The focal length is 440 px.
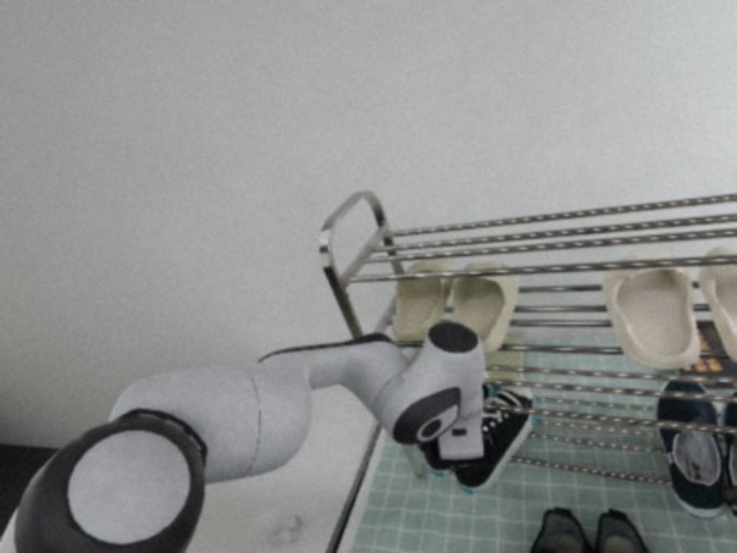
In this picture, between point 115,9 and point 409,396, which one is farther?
point 115,9

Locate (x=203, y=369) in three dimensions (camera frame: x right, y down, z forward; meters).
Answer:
(-0.159, 0.090, 0.420)

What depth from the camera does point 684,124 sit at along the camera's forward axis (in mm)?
835

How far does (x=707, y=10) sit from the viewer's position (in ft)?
2.421

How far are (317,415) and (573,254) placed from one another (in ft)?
2.644

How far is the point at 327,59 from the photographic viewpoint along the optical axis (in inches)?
37.80

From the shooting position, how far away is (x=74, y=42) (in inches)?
43.99

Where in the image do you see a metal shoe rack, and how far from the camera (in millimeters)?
(346, 308), 750 millimeters

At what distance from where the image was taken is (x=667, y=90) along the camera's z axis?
2.669 ft

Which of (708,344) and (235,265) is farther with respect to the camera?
(235,265)

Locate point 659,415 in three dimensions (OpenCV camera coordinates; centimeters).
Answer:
(52.6, 25.0, 78.5)

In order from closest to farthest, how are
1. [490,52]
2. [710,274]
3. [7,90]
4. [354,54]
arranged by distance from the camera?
[710,274] < [490,52] < [354,54] < [7,90]

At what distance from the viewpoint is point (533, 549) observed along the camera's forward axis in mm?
692

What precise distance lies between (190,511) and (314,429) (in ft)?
3.172

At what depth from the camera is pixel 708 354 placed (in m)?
0.567

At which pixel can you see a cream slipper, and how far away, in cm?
(654, 313), 63.2 cm

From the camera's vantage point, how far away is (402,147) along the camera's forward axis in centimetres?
101.9

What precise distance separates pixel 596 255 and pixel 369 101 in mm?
640

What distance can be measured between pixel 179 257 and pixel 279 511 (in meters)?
0.855
